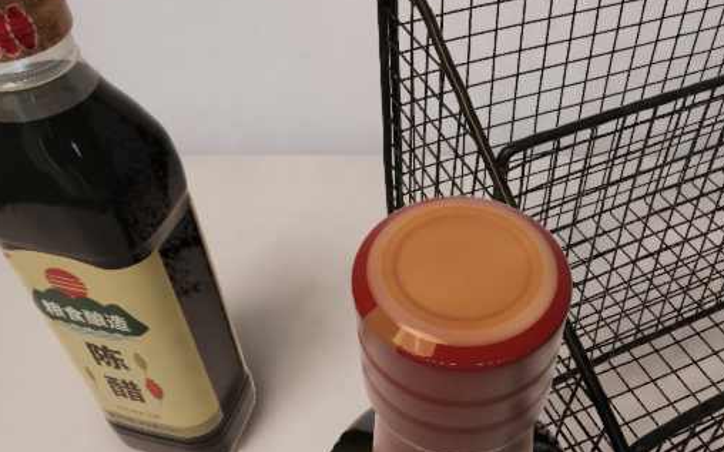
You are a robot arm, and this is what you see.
Q1. Using depth, how far is the dark vinegar bottle at pixel column 161, row 340 from point column 47, row 255? (Unit: inches)
A1. Estimated: 2.1 in.

Q2. Give me the depth of the dark vinegar bottle at pixel column 161, row 340. (Unit: inches)
A2. Its depth is about 10.3 in.

Q3. From this vantage point, how far off is the dark soy sauce bottle at pixel column 495, row 285? (Unit: inches)
A3. Close to 3.5 in.

Q4. How far are point column 620, row 116 and point column 140, row 120 from each other? (Unit: inches)
A4. Estimated: 6.2 in.

Q5. Looking at this photo, is point column 620, row 116 or point column 47, row 255 farther from where the picture was taken?
A5. Probably point column 47, row 255.

Q6. I want to know how far point column 140, row 120 is from the camera. (Unit: inches)
A6. About 8.7 in from the camera.

Q7. Depth order question: does point column 81, row 116 come after point column 485, row 70 going away from the camera?
A7. no

Q8. Taking depth into account, what's the distance between point column 233, row 345 and the dark soy sauce bottle at pixel column 495, row 285? (Unit: inches)
A8. My estimate is 9.7 in.

